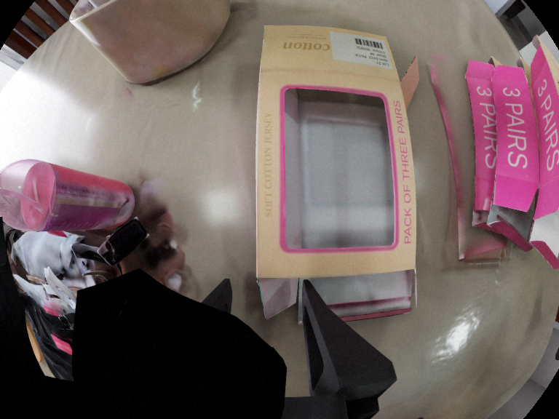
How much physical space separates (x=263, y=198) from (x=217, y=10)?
7.11 inches

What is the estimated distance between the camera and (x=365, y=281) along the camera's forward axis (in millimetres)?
147

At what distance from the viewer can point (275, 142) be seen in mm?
114

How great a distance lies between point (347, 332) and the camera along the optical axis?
0.071 metres

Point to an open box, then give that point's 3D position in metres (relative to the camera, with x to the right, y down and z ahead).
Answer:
(316,157), at (0.020, -0.028, 0.114)

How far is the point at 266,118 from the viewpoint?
0.376 feet

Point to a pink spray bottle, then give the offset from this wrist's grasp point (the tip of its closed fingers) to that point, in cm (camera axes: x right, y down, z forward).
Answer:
(66, 196), offset (-10.8, -5.3, -4.5)

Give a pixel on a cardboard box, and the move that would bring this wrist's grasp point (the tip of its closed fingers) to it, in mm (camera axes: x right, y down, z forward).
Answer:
[518, 166], offset (216, -84, -17)

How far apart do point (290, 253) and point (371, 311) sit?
0.297 feet

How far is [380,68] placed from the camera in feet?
0.380

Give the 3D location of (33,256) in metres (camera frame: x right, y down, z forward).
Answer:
(-0.223, 0.043, 0.107)

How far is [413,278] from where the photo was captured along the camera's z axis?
0.147 metres

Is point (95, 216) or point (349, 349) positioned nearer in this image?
point (349, 349)

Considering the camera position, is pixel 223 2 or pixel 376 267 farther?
pixel 223 2

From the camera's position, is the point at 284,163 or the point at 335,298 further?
the point at 335,298

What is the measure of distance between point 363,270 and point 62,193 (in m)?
0.170

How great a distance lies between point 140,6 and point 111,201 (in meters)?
0.138

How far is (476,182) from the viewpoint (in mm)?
149

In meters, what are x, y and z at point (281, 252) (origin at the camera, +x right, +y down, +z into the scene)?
(0.001, 0.022, 0.112)

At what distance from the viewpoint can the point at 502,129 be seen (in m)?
0.123
